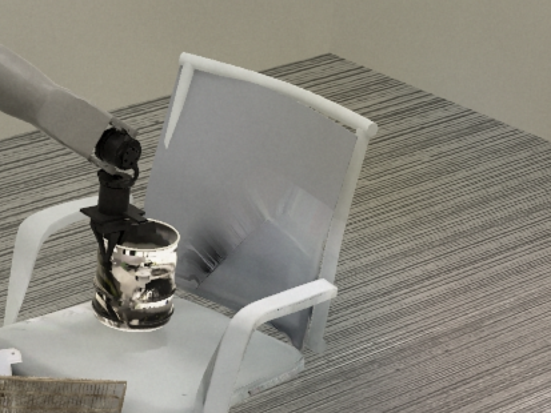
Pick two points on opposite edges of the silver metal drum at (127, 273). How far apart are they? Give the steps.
Physical size ≈ 14.6 cm
Edge pixels: (96, 270), (174, 279)
Apparent size = √((174 − 96)² + (279 − 270)²) = 79 px
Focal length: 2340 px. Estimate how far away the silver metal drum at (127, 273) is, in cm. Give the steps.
Distance = focal length × physical size ÷ apparent size = 2340 × 14.6 ÷ 79 = 432.5 cm
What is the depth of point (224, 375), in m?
4.140
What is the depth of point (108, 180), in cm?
422.7
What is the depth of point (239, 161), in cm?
450.9
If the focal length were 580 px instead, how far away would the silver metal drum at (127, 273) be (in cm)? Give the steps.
Distance = focal length × physical size ÷ apparent size = 580 × 14.6 ÷ 79 = 107.2 cm
